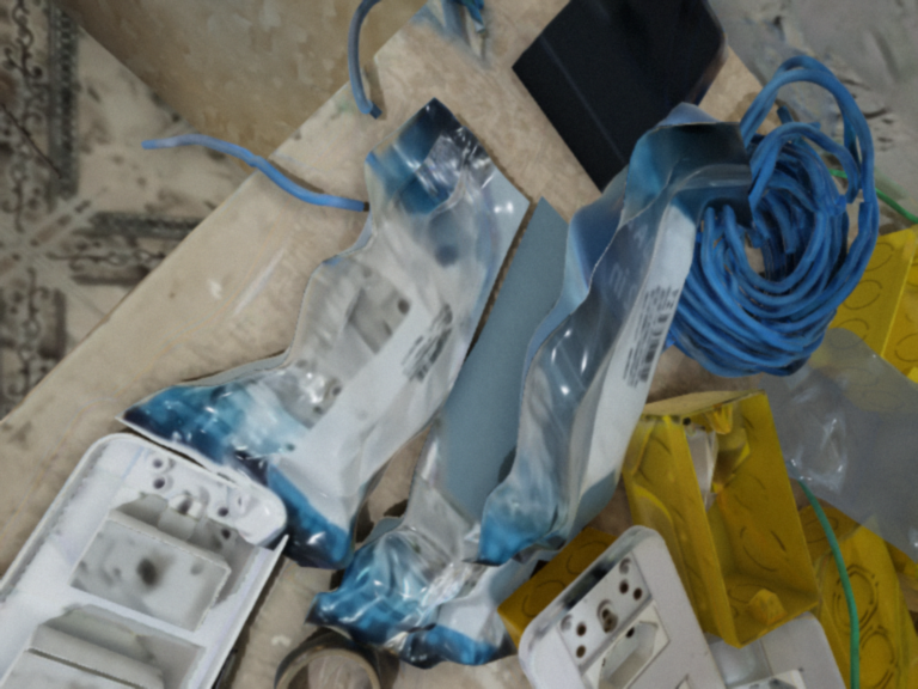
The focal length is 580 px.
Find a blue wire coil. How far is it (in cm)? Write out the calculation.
Location: (770, 343)
Opposite edges: (730, 377), (846, 87)
Size in the image = √((846 − 730)² + (377 − 87)²) = 312 px
True size ≈ 15.3 cm
Distance from the camera = focal length × true size / size in the image = 580 × 15.3 / 312 = 28.4 cm
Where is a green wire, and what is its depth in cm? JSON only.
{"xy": [813, 500], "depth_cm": 33.2}
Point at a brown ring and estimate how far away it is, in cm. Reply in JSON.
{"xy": [317, 647], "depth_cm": 22.9}
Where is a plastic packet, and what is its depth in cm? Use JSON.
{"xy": [303, 446], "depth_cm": 22.9}
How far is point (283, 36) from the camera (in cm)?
61.6
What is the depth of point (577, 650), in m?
0.23
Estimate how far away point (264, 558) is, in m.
0.24
